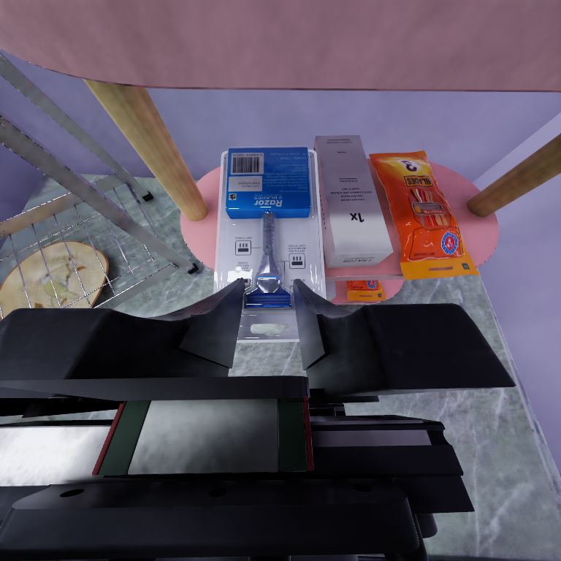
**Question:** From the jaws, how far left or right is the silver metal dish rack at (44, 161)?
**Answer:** left 213 millimetres

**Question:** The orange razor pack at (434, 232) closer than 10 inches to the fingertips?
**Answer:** yes

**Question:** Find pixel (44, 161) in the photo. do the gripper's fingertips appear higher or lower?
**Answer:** lower

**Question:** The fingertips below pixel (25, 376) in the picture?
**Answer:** no

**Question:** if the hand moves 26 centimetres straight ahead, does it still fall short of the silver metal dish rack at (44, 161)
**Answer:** no

